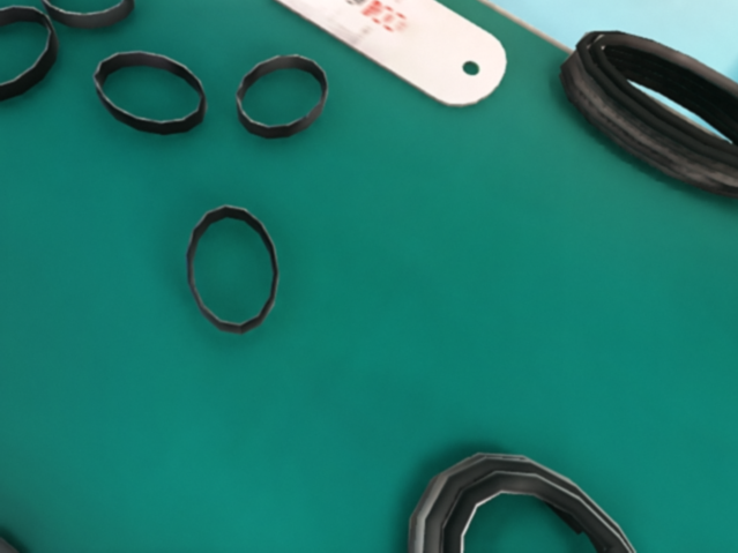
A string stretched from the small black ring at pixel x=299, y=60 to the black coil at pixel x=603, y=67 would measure 8.7 centimeters.
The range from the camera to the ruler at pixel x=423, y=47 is 16.0 centimeters.
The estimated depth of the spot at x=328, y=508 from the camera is 10.4 centimeters.
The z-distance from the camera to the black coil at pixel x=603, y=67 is 14.8 centimeters.
